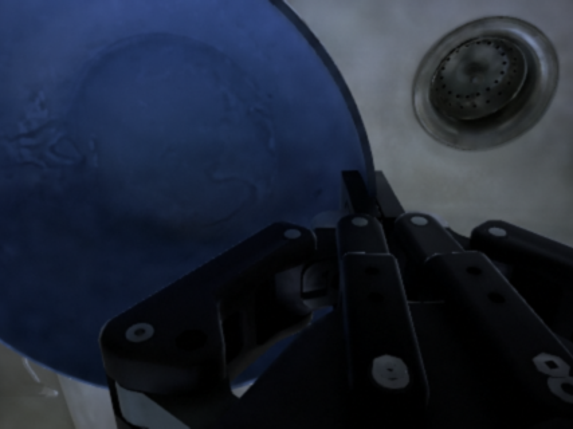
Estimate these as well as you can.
Prompt: What depth does the camera see the metal sink strainer located at (483, 78) at?
Response: The metal sink strainer located at (483, 78) appears at a camera distance of 43.3 centimeters.

Prompt: How far off is the spot at (125, 181) from whoever took this picture?
Response: In camera coordinates, the spot at (125, 181) has a depth of 22.7 centimeters.

Prompt: From the camera, how far is the spot at (534, 287)?
Response: The depth of the spot at (534, 287) is 12.7 centimeters.

Prompt: What's the range from the camera to the spot at (164, 180)?
Response: The spot at (164, 180) sits 22.5 centimeters from the camera.

Prompt: As seen in the photo, which lies farther from the camera: the spot at (39, 205) or the spot at (436, 357)?
Response: Between the spot at (39, 205) and the spot at (436, 357), the object deeper in the scene is the spot at (39, 205).

